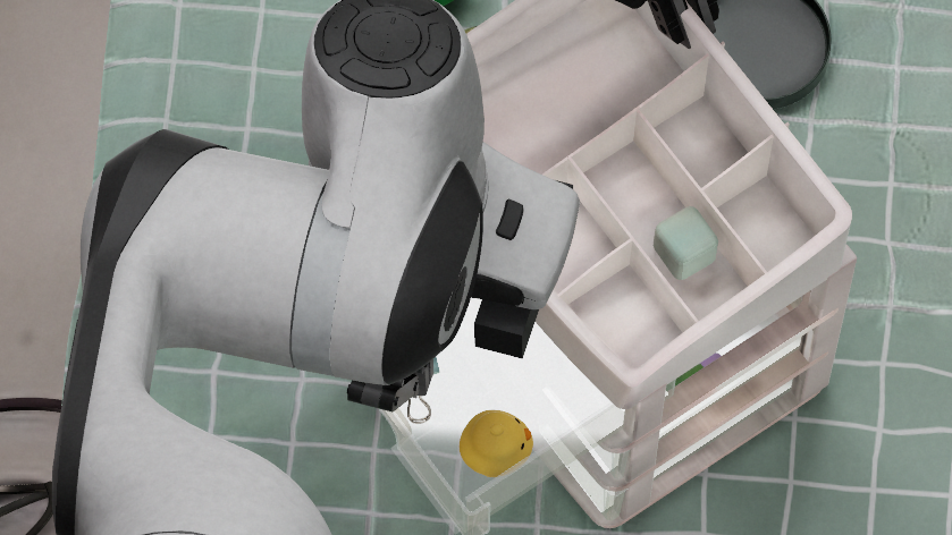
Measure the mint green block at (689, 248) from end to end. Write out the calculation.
True span ~ 3.5 cm
Endpoints: (667, 217), (703, 268)
Span in the image = sqrt((703 - 667)**2 + (268 - 217)**2) = 62 px
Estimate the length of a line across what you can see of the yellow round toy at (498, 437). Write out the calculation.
True span ~ 3.9 cm
Endpoints: (463, 461), (522, 422)
Span in the image = sqrt((522 - 463)**2 + (461 - 422)**2) = 71 px
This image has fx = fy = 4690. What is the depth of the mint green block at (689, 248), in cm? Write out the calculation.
Distance = focal length * true span / span in the image = 4690 * 3.5 / 62 = 264.8 cm
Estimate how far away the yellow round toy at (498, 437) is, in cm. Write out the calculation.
Distance = focal length * true span / span in the image = 4690 * 3.9 / 71 = 257.6 cm
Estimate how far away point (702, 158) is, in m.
2.540
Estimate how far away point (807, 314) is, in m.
2.576
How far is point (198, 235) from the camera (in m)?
2.191
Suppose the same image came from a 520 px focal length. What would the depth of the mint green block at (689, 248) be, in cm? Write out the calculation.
Distance = focal length * true span / span in the image = 520 * 3.5 / 62 = 29.4 cm
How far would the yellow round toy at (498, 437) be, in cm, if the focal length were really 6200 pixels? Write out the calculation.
Distance = focal length * true span / span in the image = 6200 * 3.9 / 71 = 340.6 cm
